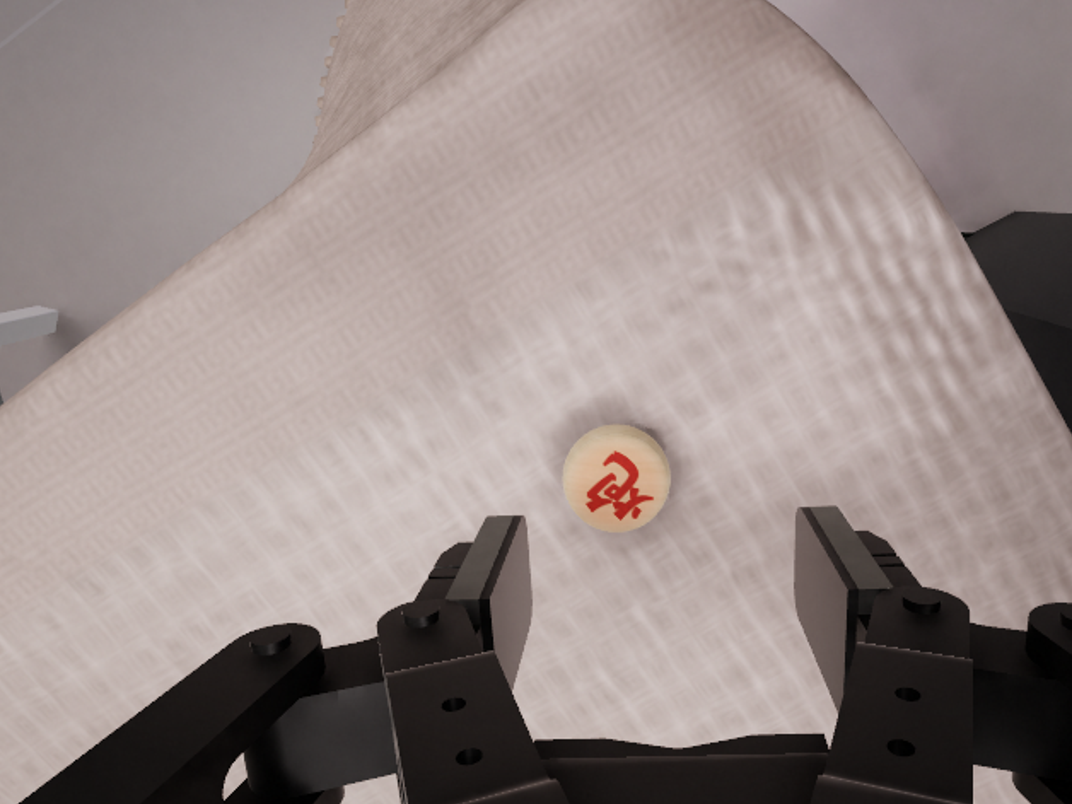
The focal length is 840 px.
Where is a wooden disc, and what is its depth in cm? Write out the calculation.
Location: (601, 477)
Opposite edges: (563, 478), (670, 478)
Size in pixels = 670 − 563 = 107 px
Physical size ≈ 2.4 cm
Depth = focal length × physical size / size in pixels = 840 × 2.4 / 107 = 18.8 cm
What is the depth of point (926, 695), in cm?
8.4
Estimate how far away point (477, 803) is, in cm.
6.8
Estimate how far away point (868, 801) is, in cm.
6.6
